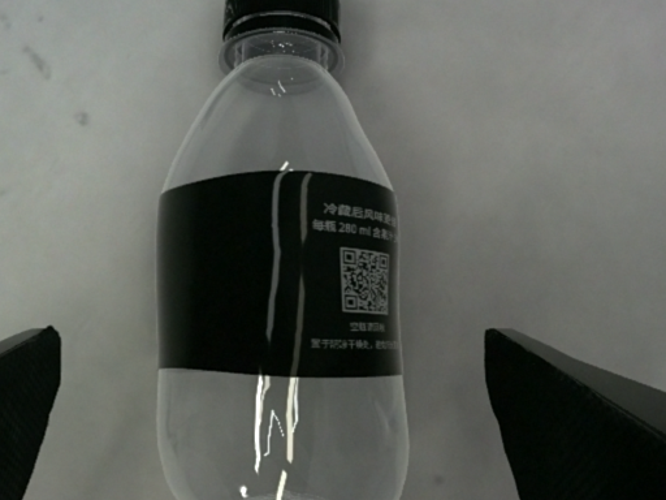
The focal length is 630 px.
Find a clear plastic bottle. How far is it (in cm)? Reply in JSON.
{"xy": [250, 386], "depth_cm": 12.5}
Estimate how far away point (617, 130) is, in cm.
19.4
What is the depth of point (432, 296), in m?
0.194
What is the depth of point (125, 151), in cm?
19.6
